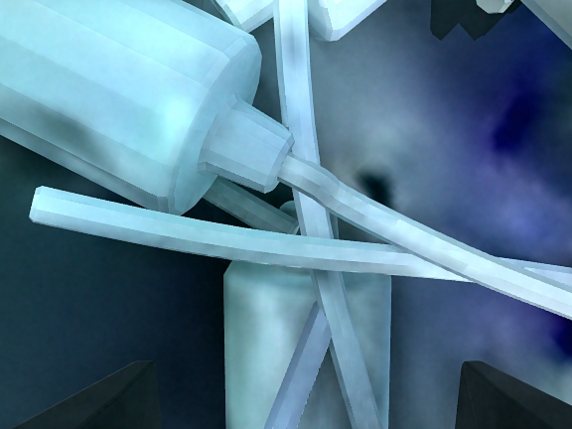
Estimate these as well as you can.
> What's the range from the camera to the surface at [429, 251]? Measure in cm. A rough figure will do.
9 cm.
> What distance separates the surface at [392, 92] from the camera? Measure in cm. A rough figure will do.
11 cm.
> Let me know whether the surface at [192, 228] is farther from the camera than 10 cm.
No.
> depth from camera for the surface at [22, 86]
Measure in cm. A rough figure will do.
8 cm.
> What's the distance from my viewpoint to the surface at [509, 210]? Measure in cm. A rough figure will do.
10 cm.
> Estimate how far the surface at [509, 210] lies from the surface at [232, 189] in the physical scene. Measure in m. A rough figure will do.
0.04 m.
